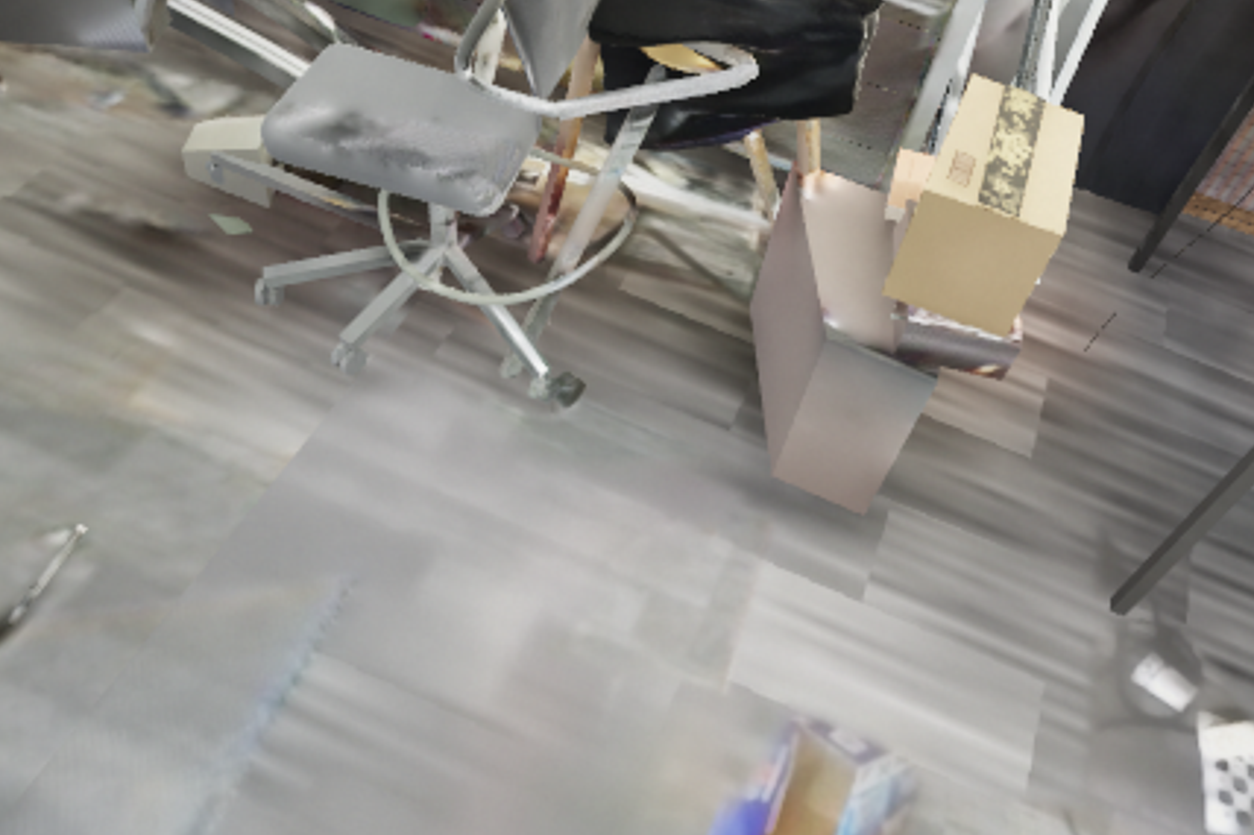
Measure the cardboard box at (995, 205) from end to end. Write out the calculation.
Real size ≈ 40.8 cm
Edge pixels: (949, 319), (1040, 96)
Size in the image = √((1040 - 949)² + (319 - 96)²) = 241 px
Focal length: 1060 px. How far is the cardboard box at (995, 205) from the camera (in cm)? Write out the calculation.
Depth = focal length · real size / size in the image = 1060 · 40.8 / 241 = 179.5 cm
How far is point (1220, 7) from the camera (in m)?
2.50
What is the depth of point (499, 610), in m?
1.89
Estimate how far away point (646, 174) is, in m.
2.70
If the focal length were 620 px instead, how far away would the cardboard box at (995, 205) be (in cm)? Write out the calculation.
Depth = focal length · real size / size in the image = 620 · 40.8 / 241 = 105.0 cm
